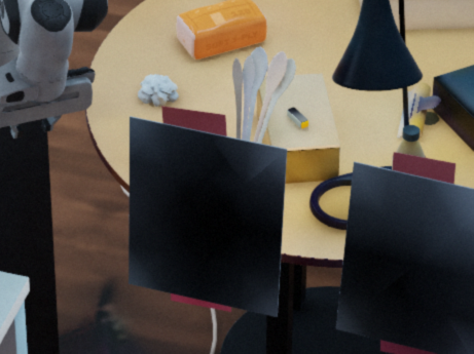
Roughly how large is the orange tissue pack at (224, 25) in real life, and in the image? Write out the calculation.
True size ≈ 18.1 cm
Opposite edges: (178, 38), (265, 15)
Size in the image = √((265 − 178)² + (38 − 15)²) = 90 px
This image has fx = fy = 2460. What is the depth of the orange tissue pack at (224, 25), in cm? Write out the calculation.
Depth = focal length × true size ÷ size in the image = 2460 × 18.1 ÷ 90 = 494.7 cm
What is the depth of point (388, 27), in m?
4.348
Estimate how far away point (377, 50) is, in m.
4.343
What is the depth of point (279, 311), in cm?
498.1
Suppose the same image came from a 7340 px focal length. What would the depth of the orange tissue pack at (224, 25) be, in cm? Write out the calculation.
Depth = focal length × true size ÷ size in the image = 7340 × 18.1 ÷ 90 = 1476.2 cm
